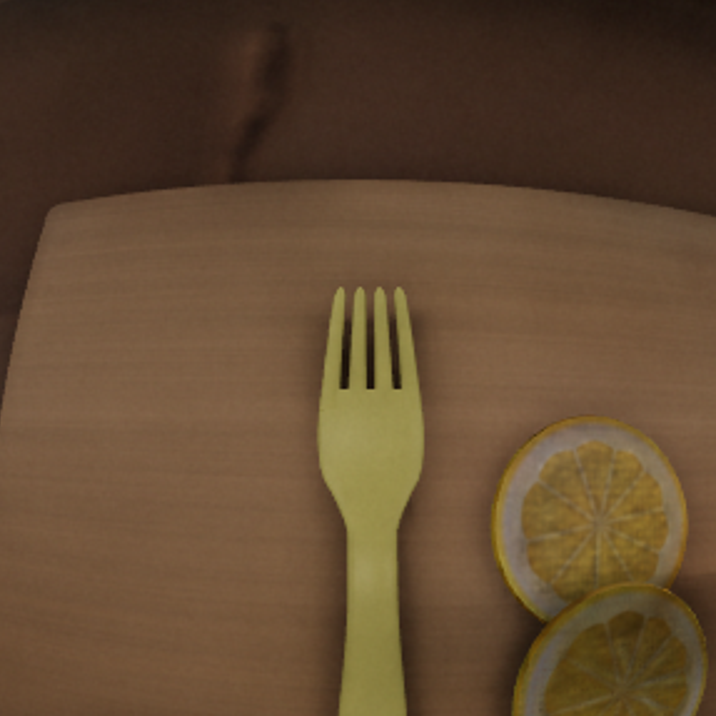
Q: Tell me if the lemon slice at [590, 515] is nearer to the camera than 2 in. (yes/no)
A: No.
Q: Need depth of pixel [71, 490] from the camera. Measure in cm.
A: It's about 13.5 cm away.
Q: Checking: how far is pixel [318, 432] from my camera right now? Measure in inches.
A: Estimated at 5.5 in.
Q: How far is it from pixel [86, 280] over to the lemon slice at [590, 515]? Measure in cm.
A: ~16.8 cm
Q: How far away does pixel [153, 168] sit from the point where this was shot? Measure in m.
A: That's 0.192 m.
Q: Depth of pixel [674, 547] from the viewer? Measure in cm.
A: It's 12.5 cm away.
